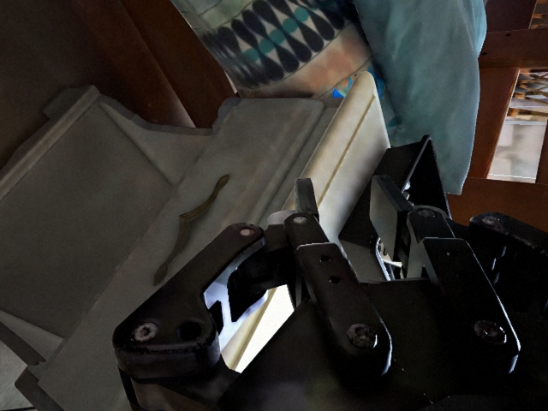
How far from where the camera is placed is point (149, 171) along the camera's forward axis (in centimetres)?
86.6

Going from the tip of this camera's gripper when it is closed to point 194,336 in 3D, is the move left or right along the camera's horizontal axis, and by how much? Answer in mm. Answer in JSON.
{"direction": "left", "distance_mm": 48}

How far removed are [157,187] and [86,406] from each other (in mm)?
620

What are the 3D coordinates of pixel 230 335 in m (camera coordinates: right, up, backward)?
(-0.013, -0.040, -0.118)

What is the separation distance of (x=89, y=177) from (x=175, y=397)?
76.1 centimetres

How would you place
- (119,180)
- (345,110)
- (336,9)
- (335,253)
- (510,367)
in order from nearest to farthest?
(510,367) < (335,253) < (345,110) < (336,9) < (119,180)

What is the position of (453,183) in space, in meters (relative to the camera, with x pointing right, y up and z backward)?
(0.249, 0.030, -0.538)

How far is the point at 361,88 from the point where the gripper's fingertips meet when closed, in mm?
276

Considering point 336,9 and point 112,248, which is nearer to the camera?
point 336,9

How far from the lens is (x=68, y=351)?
366 millimetres

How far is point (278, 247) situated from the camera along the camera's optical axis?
0.411 ft

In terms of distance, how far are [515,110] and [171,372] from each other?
2.014 m

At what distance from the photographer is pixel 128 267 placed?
404mm

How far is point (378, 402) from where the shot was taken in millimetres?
71

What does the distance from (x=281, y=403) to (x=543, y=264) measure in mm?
84

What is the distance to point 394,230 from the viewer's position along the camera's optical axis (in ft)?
0.464

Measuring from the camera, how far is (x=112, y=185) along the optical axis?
0.798 metres

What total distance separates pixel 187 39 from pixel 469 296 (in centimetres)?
64.1

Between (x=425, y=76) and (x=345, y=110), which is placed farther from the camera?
(x=425, y=76)

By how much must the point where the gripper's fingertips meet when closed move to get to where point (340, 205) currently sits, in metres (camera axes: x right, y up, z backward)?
(0.040, -0.004, -0.228)

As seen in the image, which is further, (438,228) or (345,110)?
(345,110)

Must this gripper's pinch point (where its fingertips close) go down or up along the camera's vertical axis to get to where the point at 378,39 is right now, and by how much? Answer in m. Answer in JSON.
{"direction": "up", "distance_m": 0.191}

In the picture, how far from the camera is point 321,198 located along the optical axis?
369 mm

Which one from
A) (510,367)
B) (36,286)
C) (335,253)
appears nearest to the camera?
(510,367)

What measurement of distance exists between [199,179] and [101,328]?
18.7cm

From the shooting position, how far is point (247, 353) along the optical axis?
1.017ft

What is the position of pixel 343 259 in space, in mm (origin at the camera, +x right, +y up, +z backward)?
(18, -14, -100)
